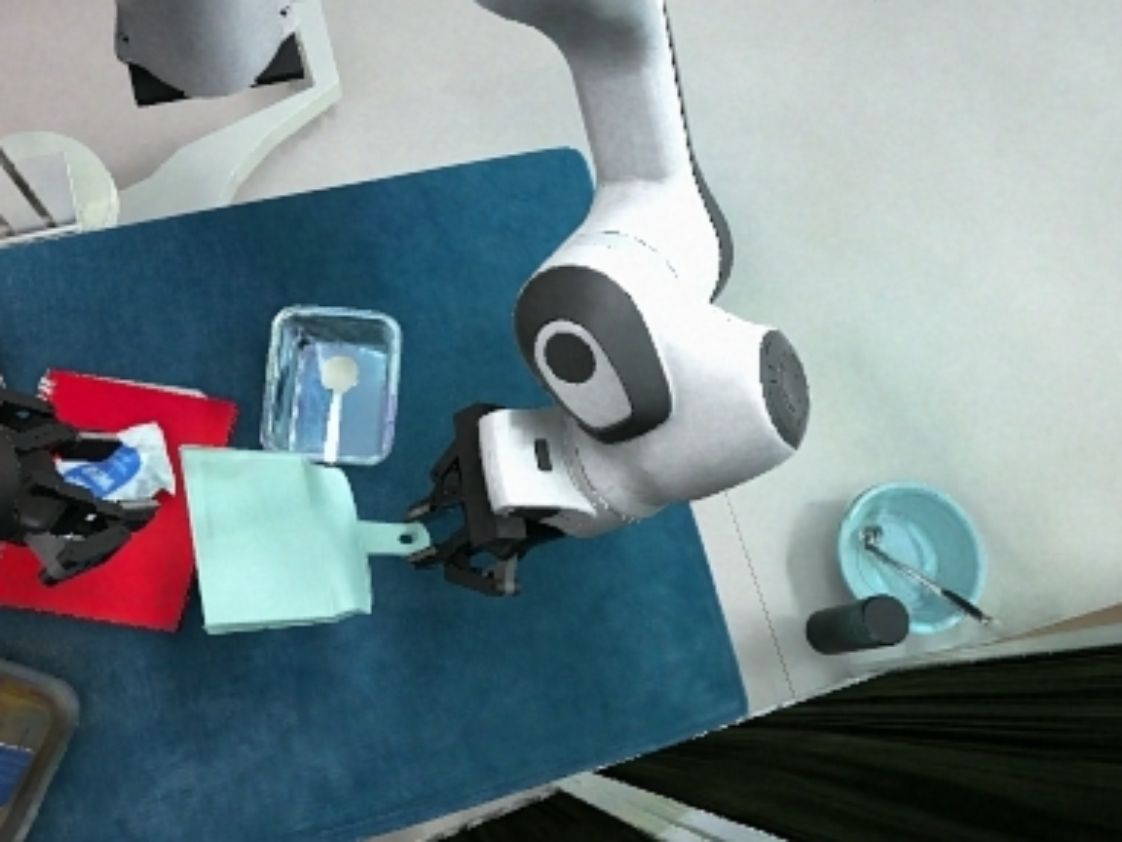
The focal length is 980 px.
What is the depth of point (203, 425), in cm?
88.9
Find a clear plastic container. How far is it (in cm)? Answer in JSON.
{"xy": [290, 428], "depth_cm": 90.5}
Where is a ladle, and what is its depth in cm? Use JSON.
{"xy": [872, 539], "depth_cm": 168.3}
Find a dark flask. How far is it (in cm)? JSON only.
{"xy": [854, 630], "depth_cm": 145.0}
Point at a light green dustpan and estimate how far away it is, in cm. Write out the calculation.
Pixel: (305, 551)
Endpoints: (300, 453), (317, 622)
Apparent size = sqrt((317 - 300)^2 + (622 - 453)^2) = 170 px
Actual size: about 12.1 cm
Distance from the camera = focal length * actual size / apparent size = 980 * 12.1 / 170 = 69.8 cm
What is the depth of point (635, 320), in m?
0.54
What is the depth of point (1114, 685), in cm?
83.8
